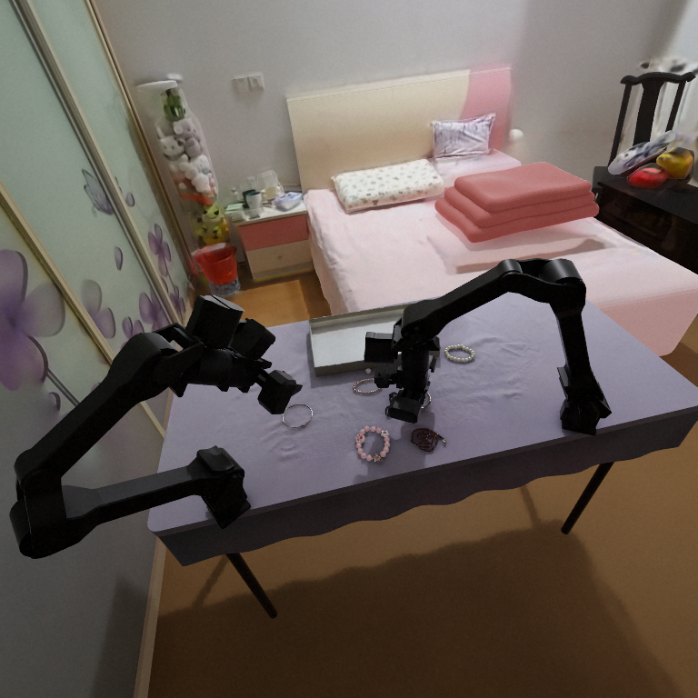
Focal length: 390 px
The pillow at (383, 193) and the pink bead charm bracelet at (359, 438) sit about 2.1 m from each other.
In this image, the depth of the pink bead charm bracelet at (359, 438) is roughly 0.9 m.
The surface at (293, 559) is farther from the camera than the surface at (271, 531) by 0.6 m.
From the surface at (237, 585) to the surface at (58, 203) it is 1.5 m.
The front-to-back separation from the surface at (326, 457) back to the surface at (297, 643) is 0.4 m.
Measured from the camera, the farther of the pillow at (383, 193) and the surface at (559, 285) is the pillow at (383, 193).
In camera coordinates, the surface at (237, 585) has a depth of 1.4 m.
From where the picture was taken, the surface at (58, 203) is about 1.4 m away.
